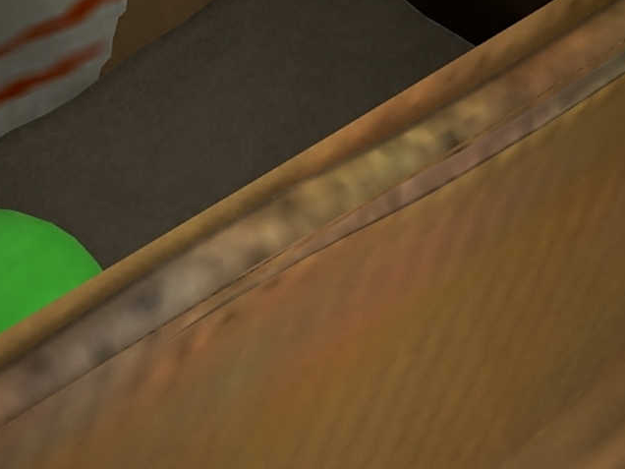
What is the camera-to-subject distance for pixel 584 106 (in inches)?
13.93

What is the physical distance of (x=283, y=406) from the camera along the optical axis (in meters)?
0.353

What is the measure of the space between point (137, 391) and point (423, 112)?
0.055 metres

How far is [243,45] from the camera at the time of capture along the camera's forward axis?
1.825ft

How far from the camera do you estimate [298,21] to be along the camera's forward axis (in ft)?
1.849

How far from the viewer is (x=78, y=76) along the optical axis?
0.587 metres

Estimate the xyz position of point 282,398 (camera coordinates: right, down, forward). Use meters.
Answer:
(-0.004, 0.021, 0.352)

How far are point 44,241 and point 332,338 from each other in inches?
4.96

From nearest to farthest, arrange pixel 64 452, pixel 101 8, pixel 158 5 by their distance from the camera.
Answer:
pixel 64 452 < pixel 101 8 < pixel 158 5

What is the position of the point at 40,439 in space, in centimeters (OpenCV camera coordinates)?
(-3.2, 2.4, 32.0)

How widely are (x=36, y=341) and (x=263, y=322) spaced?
0.029 metres

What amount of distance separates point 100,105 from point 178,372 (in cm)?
22.4

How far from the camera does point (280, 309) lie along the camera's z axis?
1.104 ft

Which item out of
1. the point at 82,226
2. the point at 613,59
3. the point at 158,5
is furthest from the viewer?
the point at 158,5

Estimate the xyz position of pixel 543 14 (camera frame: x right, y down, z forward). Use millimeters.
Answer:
(30, -29, 354)

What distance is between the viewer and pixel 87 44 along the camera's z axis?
1.892ft

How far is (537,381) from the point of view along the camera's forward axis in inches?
15.81

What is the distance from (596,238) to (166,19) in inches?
12.49

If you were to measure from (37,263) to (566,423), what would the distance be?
0.098 metres

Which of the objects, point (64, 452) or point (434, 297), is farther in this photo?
point (434, 297)

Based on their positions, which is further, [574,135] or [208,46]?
[208,46]

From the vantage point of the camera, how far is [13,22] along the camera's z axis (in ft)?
1.815

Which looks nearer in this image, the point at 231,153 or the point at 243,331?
the point at 243,331
